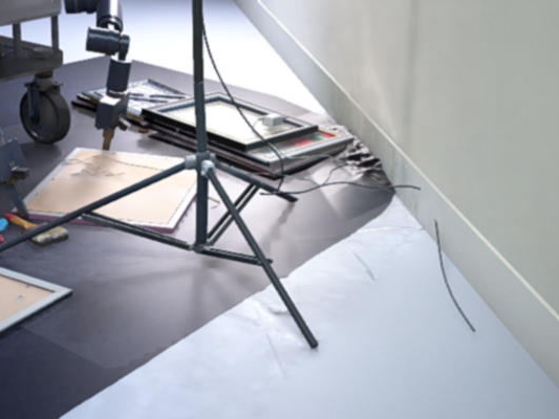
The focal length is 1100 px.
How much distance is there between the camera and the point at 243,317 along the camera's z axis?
2178 mm

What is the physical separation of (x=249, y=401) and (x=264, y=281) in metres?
0.48

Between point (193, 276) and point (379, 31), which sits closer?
point (193, 276)

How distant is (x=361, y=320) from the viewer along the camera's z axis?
86.38 inches

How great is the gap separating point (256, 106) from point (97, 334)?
135.4 centimetres

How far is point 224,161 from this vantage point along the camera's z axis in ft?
9.93

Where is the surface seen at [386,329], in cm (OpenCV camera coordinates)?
(20.9, 23.5, 216.1)

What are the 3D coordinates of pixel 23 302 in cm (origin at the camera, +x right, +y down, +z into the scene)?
(-50.5, 18.3, 217.6)

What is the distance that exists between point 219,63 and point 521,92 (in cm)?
213.2

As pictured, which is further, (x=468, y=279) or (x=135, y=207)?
(x=135, y=207)

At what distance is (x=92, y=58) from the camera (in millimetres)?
4088

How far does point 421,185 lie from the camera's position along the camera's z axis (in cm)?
266.7

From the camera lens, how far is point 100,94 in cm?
344.2

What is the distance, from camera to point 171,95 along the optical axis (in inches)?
136.50

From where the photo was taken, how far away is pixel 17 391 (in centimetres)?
188.6

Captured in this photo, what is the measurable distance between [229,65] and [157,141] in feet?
3.17

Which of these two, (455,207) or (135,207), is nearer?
(455,207)

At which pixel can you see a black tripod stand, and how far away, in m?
(203, 166), 2.305 m
